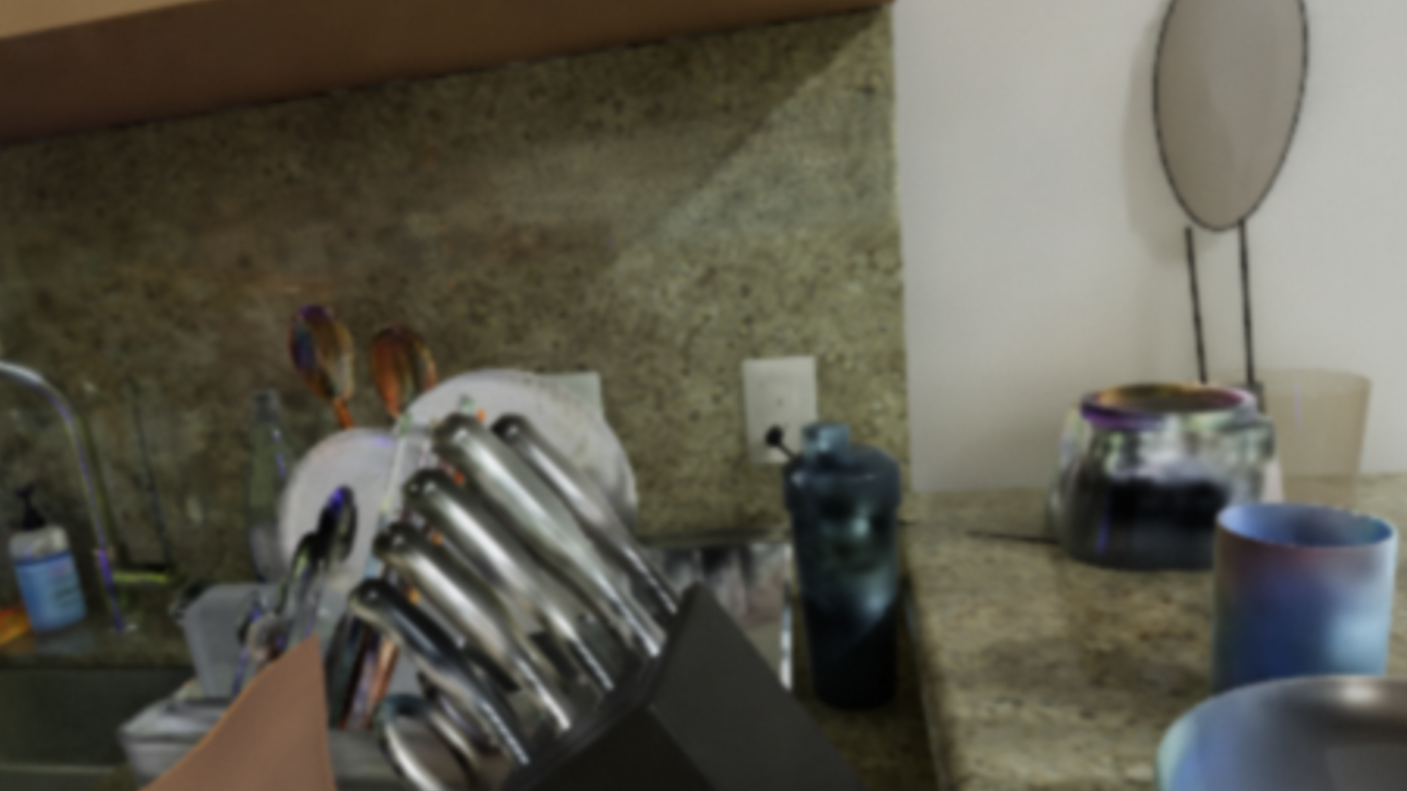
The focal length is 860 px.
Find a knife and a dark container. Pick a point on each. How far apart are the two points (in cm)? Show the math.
Knife: at (461, 511), depth ≈ 37.6 cm
Dark container: at (861, 673), depth ≈ 69.2 cm
Gap in the image plane ≈ 29.2 cm
Depth gap = 69.2 - 37.6 = 31.6 cm
Distance = √(gap in the image plane² + depth gap²) = √(29.2² + 31.6²) = 43.0 cm
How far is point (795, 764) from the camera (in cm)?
39.0
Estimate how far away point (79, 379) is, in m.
1.06
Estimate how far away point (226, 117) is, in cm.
94.5
